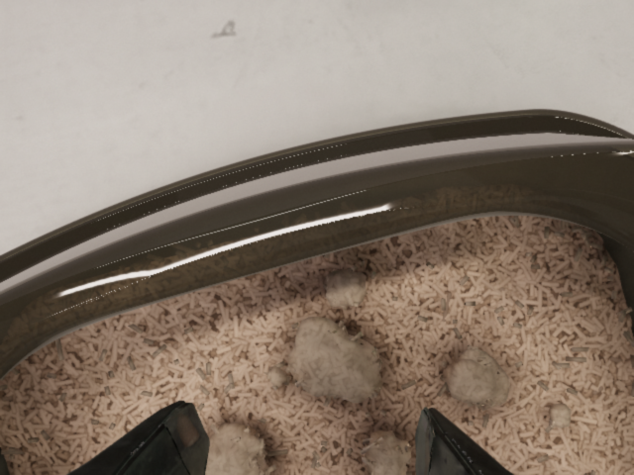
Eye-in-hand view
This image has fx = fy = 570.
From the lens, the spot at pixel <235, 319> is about 7.9 in away.
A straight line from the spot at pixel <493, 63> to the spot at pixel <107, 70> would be 6.5 in long.
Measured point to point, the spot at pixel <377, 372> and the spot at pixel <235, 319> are 2.1 in apart.
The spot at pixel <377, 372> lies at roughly 7.4 in from the camera.
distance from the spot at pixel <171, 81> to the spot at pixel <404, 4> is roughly 4.2 in
